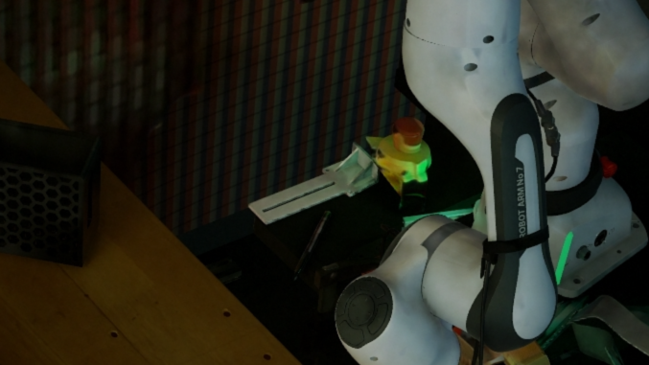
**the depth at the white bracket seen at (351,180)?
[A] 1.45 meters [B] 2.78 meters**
B

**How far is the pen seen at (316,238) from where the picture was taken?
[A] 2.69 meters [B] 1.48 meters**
A

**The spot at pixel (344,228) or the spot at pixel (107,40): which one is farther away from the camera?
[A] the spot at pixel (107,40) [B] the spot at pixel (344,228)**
A

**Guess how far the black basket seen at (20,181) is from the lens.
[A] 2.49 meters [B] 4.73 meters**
A

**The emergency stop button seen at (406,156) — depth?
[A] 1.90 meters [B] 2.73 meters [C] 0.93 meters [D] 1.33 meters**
B

